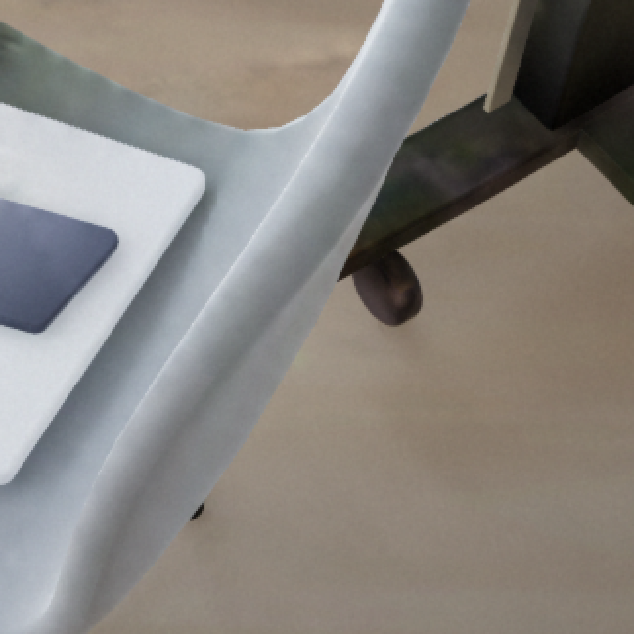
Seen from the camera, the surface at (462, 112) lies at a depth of 7.1 ft.
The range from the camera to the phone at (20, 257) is 5.1 ft.
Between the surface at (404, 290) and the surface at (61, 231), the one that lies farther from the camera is the surface at (404, 290).
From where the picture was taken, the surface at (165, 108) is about 5.4 ft away.
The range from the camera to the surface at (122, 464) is 3.9 ft.
